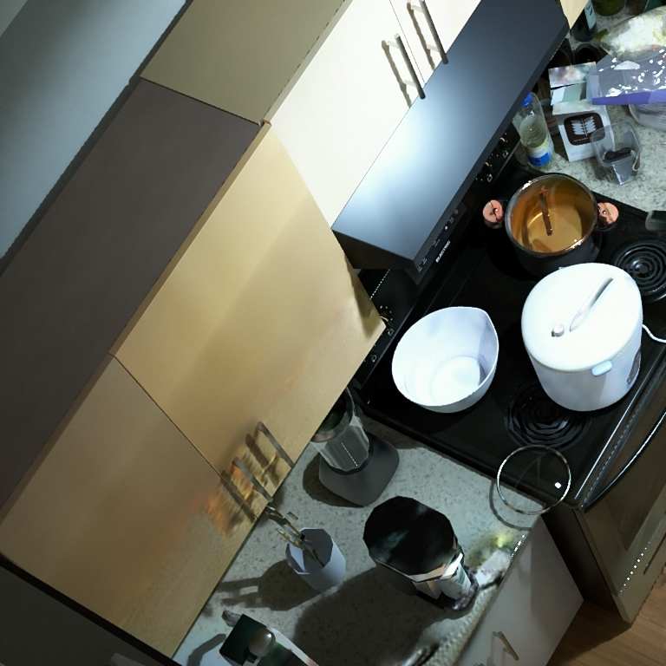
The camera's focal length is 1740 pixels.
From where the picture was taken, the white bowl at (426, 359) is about 4.2 meters away.
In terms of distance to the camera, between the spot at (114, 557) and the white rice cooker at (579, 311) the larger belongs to the white rice cooker at (579, 311).
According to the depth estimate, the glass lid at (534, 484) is 4.0 meters from the camera.
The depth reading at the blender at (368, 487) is 4.2 meters.
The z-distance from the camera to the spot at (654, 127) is 4.5 meters.
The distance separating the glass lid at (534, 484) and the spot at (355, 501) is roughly 0.4 meters.
